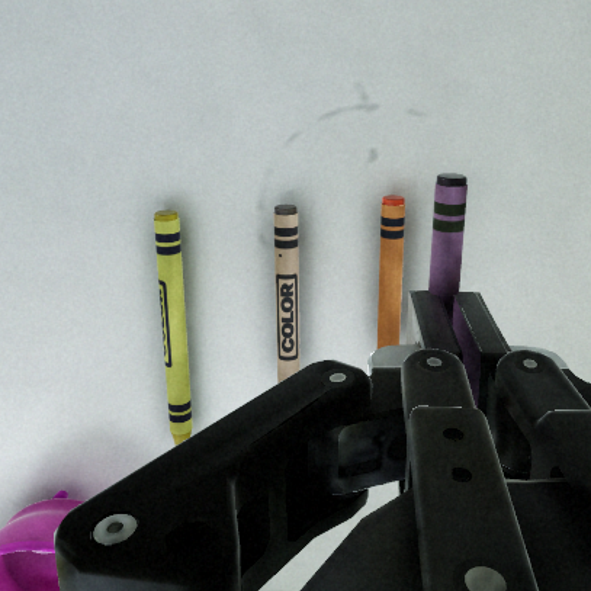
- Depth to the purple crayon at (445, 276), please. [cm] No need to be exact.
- Close to 16 cm.
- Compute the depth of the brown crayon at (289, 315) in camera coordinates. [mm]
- About 220 mm.
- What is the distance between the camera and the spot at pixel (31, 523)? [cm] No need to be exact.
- The depth is 23 cm.
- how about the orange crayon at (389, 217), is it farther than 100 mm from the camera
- Yes
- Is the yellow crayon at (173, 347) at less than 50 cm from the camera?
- Yes
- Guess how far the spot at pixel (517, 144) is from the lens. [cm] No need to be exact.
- I'd say 21 cm.
